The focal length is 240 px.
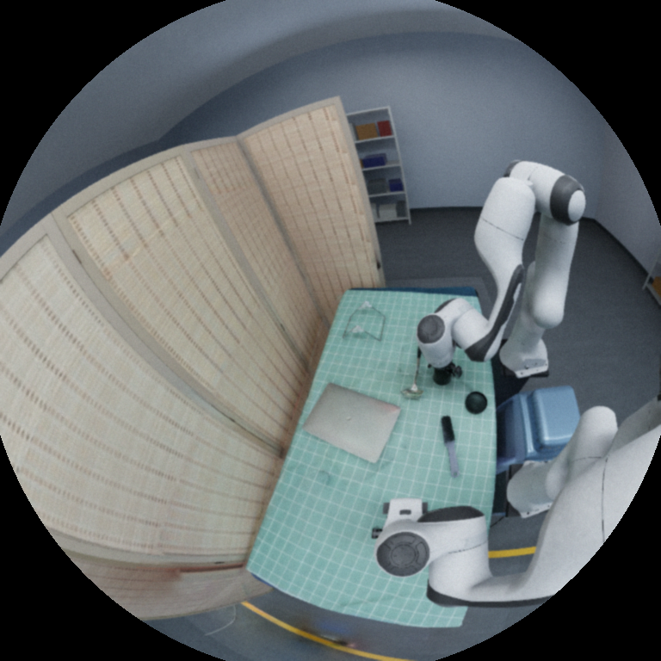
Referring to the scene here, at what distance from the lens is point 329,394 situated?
2.891ft

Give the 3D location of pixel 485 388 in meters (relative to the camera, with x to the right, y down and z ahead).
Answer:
(0.559, 0.209, 0.716)

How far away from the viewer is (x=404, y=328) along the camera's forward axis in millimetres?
1010

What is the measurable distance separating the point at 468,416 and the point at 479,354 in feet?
1.119

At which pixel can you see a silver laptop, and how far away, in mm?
(351, 416), 797 mm

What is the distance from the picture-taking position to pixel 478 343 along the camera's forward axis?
0.465m

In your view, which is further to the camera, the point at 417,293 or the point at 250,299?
the point at 417,293

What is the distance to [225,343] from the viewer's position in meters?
0.681

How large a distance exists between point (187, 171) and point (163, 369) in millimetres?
555

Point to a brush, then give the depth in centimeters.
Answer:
(447, 437), 63.5 centimeters

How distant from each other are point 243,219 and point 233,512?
1.042 meters

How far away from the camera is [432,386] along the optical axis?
2.613 feet

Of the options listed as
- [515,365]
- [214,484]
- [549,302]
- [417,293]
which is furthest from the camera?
[417,293]

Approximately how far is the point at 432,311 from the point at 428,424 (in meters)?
0.535

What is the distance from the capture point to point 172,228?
48.4 centimetres

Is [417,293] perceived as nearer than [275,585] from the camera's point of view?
No

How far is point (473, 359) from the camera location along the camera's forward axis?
1.602ft

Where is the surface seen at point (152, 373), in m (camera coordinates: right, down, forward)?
(-0.399, 0.098, 0.427)

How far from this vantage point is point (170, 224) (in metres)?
0.476
